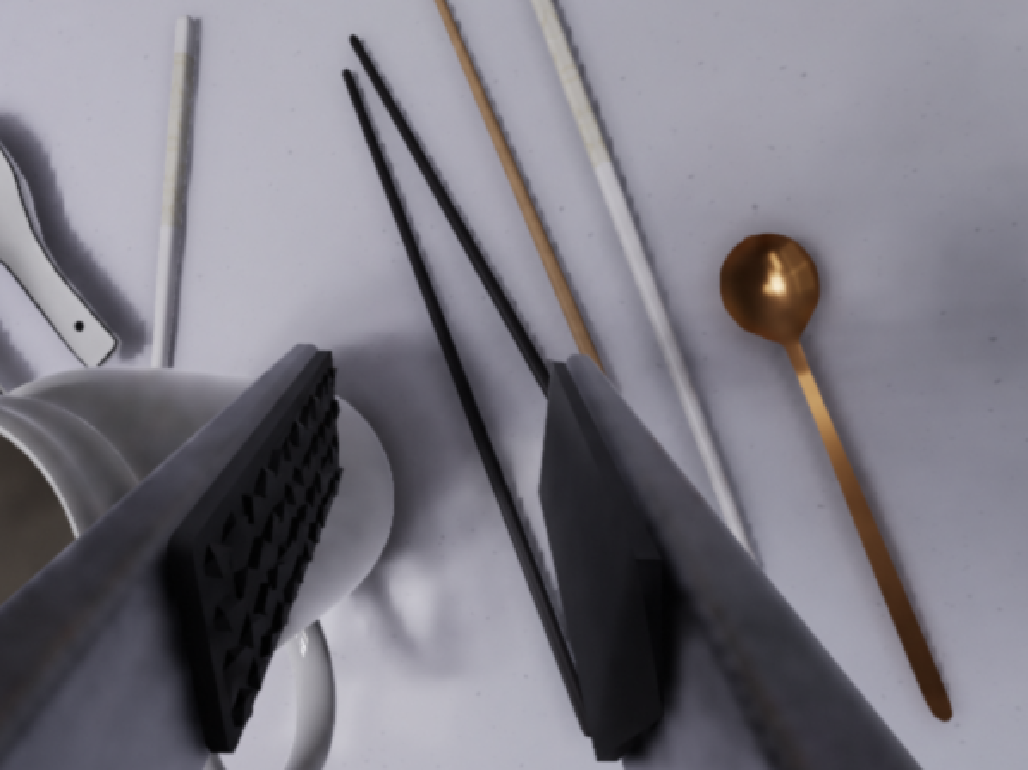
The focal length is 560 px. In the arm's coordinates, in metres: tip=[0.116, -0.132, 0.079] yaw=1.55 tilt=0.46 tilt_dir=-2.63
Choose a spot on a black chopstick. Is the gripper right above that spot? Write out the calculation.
Black chopstick: at (458, 370)
Spot straight below the gripper: (519, 414)
Offset right in the image ≈ -0.020 m
Offset up in the image ≈ 0.014 m
Image right, in the arm's axes = (cos(yaw), sin(yaw)) = (cos(1.55), sin(1.55)) = (0.021, 1.000)
Image up, in the arm's axes = (-sin(yaw), cos(yaw)) = (-1.000, 0.021)
Move = offset right × image right + offset up × image up = -0.020 × (0.021, 1.000) + 0.014 × (-1.000, 0.021) = (-0.014, -0.020) m
Goal = tip + move = (0.116, -0.132) + (-0.014, -0.020) = (0.102, -0.152) m
Distance to move = √((-0.014)² + (-0.020)²) = 0.024 m
Lined up (within 0.02 m)? 0.024 ≥ 0.02, so no
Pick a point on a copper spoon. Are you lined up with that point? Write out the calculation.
Copper spoon: at (757, 267)
Spot straight below the gripper: (519, 414)
Offset right in the image ≈ 0.069 m
Offset up in the image ≈ 0.045 m
Image right, in the arm's axes = (cos(yaw), sin(yaw)) = (cos(1.55), sin(1.55)) = (0.021, 1.000)
Image up, in the arm's axes = (-sin(yaw), cos(yaw)) = (-1.000, 0.021)
Move = offset right × image right + offset up × image up = 0.069 × (0.021, 1.000) + 0.045 × (-1.000, 0.021) = (-0.044, 0.070) m
Goal = tip + move = (0.116, -0.132) + (-0.044, 0.070) = (0.072, -0.062) m
Distance to move = √((-0.044)² + 0.070²) = 0.083 m
Lined up (within 0.02 m)? 0.083 ≥ 0.02, so no
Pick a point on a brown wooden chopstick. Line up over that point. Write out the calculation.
Brown wooden chopstick: at (525, 200)
Spot straight below the gripper: (519, 414)
Offset right in the image ≈ 0.000 m
Offset up in the image ≈ 0.068 m
Image right, in the arm's axes = (cos(yaw), sin(yaw)) = (cos(1.55), sin(1.55)) = (0.021, 1.000)
Image up, in the arm's axes = (-sin(yaw), cos(yaw)) = (-1.000, 0.021)
Move = offset right × image right + offset up × image up = 0.000 × (0.021, 1.000) + 0.068 × (-1.000, 0.021) = (-0.068, 0.001) m
Goal = tip + move = (0.116, -0.132) + (-0.068, 0.001) = (0.048, -0.131) m
Distance to move = √((-0.068)² + 0.001²) = 0.068 m
Already lined up (within 0.02 m)? 0.068 ≥ 0.02, so no
